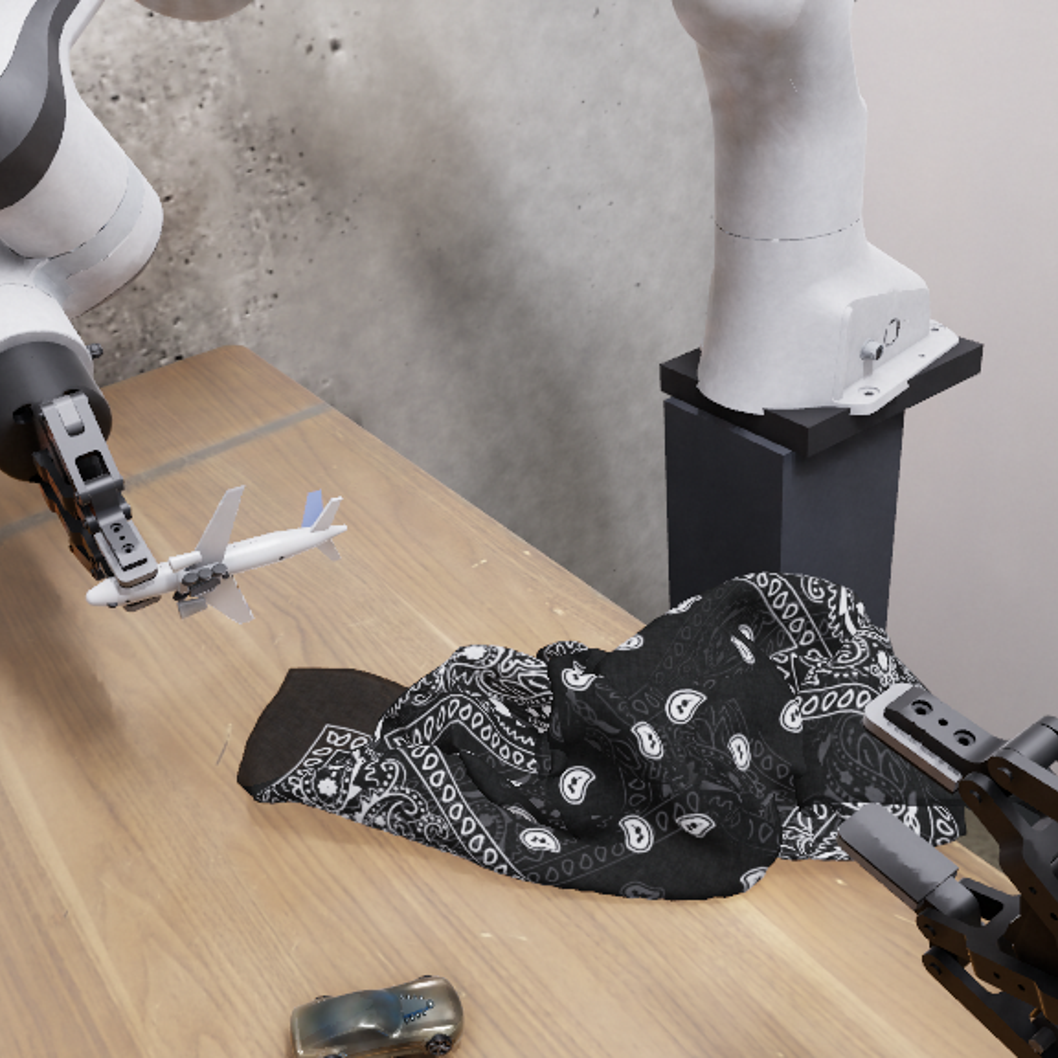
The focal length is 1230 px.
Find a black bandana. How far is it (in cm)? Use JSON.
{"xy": [770, 726], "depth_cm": 62.4}
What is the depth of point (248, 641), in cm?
85.5
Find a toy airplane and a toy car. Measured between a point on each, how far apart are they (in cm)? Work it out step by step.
Toy airplane: pixel (199, 570), depth ≈ 66.8 cm
Toy car: pixel (434, 1020), depth ≈ 56.1 cm
Offset across the image ≈ 23.8 cm
Depth offset = 66.8 - 56.1 = 10.7 cm
Distance = sqrt(offset across the image^2 + depth offset^2) = sqrt(23.8^2 + 10.7^2) = 26.1 cm
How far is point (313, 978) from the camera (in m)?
0.608
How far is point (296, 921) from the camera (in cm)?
64.0
